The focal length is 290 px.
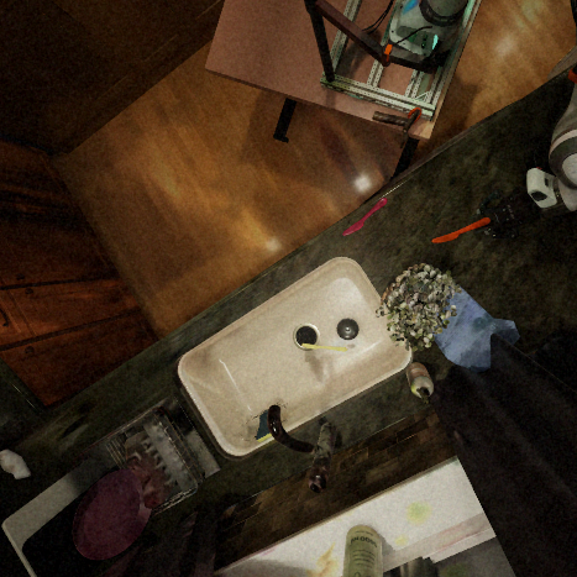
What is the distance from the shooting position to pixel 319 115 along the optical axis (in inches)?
66.56

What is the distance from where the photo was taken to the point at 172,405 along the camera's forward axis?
111.7cm

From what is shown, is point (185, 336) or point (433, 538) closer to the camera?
point (433, 538)

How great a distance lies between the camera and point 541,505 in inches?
15.12

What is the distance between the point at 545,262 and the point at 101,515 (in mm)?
1501

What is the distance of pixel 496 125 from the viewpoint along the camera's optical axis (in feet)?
2.277

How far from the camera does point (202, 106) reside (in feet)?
6.263

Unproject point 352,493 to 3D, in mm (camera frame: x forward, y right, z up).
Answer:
(767, 188, -513)

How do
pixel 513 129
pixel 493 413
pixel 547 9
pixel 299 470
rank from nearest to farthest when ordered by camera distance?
pixel 493 413 → pixel 513 129 → pixel 299 470 → pixel 547 9

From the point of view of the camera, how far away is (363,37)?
1.995 feet

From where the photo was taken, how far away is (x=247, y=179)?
1.886 metres

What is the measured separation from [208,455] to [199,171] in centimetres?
164.0

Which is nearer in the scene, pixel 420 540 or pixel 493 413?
pixel 493 413

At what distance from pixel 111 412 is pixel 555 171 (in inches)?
59.62

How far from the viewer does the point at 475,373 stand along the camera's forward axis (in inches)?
30.76

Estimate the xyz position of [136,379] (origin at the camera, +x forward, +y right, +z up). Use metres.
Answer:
(1.162, -0.495, -0.301)

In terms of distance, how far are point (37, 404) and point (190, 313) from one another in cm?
91.7
